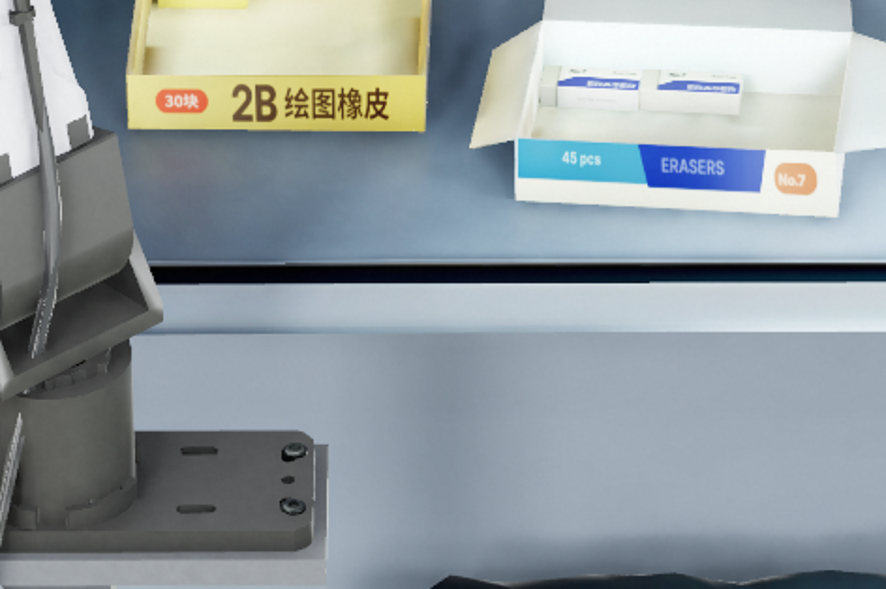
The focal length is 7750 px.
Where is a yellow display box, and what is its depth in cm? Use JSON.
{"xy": [351, 45], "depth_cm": 331.8}
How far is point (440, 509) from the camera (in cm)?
359.8
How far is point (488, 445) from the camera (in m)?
3.578
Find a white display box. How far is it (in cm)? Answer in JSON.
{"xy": [841, 85], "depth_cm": 326.5}
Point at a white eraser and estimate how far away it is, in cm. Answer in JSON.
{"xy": [701, 85], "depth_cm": 325.7}
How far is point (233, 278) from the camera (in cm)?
318.2
